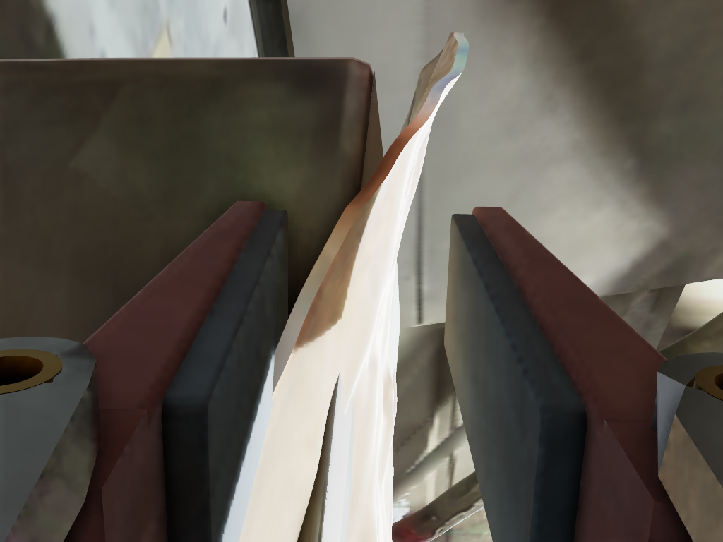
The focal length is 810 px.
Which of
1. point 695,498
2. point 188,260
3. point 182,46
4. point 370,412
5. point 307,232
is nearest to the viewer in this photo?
point 695,498

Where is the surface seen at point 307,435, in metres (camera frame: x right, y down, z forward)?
(-0.007, 0.022, 0.108)

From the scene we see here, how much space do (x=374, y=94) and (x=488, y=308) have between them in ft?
0.239

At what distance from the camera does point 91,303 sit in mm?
126

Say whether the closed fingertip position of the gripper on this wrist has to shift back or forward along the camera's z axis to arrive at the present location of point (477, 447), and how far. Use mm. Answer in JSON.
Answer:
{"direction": "back", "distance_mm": 30}

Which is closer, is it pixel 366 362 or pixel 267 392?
pixel 267 392

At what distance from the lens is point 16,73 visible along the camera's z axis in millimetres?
141

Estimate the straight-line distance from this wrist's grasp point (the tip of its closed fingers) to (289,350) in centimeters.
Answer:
1.9

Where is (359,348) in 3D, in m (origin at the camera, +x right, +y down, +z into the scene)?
(0.000, 0.012, 0.127)

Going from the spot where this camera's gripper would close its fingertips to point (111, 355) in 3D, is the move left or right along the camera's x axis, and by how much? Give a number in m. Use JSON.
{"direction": "left", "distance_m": 0.019}

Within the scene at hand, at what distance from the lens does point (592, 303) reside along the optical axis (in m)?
0.072

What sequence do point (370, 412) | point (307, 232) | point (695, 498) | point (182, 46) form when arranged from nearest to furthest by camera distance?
point (695, 498) → point (307, 232) → point (370, 412) → point (182, 46)

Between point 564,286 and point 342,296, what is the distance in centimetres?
4.0

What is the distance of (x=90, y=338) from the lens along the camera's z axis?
6.2cm

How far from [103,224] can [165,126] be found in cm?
1.9

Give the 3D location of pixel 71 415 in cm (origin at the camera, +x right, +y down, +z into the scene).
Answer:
(-1.4, 0.7, 3.9)

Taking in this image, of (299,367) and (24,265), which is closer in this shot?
(299,367)

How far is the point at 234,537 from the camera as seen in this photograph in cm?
6.7

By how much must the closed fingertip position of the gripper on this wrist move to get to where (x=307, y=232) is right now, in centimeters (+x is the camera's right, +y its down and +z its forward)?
(-0.9, -0.8, 1.5)

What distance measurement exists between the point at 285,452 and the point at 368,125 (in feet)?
0.192

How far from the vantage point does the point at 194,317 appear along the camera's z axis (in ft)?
0.218

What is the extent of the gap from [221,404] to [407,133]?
0.064 meters

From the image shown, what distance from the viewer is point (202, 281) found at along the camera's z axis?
7.5 cm

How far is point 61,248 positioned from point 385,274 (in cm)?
5.2

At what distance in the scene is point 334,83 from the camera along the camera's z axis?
0.135 metres

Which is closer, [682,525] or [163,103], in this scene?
[682,525]

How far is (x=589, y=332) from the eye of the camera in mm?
65
